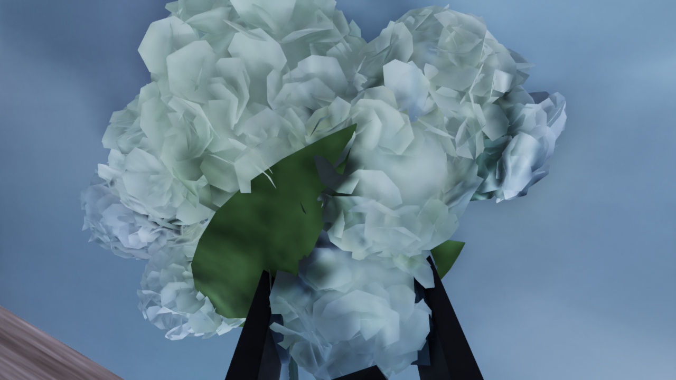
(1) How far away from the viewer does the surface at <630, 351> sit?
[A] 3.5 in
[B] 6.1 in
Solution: [B]
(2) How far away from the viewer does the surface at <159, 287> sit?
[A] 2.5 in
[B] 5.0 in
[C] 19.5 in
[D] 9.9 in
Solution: [B]
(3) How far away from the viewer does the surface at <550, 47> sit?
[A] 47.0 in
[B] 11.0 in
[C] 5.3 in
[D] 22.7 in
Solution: [C]
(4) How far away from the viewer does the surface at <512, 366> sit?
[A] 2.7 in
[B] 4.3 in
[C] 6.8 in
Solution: [C]
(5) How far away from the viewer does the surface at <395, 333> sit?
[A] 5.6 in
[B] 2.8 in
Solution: [B]
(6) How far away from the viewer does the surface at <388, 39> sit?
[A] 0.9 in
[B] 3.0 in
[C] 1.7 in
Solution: [B]
